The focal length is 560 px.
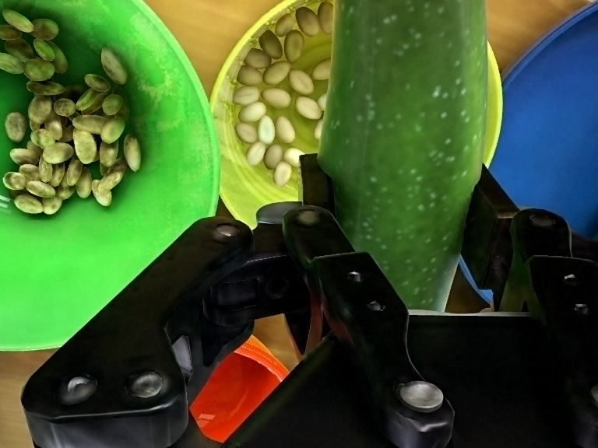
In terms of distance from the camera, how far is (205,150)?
0.670 feet

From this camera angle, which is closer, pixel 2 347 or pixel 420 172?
pixel 420 172

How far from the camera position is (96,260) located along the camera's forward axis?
25.0 cm

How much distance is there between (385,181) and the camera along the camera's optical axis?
0.139m

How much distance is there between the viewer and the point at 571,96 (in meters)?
0.278

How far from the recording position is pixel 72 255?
253 millimetres

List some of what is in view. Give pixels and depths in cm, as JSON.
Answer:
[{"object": "oval seed", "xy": [17, 124], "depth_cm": 24.2}, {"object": "seeds", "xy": [111, 132], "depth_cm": 23.7}]

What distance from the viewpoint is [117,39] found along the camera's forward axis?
8.61 inches

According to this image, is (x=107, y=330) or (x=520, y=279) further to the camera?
(x=520, y=279)

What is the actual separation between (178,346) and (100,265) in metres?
0.156

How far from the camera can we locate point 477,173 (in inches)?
5.80

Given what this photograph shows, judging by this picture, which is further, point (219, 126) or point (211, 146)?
point (219, 126)

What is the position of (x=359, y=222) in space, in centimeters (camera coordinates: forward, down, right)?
(14.6, 0.0, 1.6)

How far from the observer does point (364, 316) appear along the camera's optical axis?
8.9 cm

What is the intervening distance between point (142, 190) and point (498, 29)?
0.179m

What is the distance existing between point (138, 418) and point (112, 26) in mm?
176

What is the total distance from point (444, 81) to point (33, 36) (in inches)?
7.16

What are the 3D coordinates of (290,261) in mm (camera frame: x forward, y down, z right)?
(122, 8, -2)
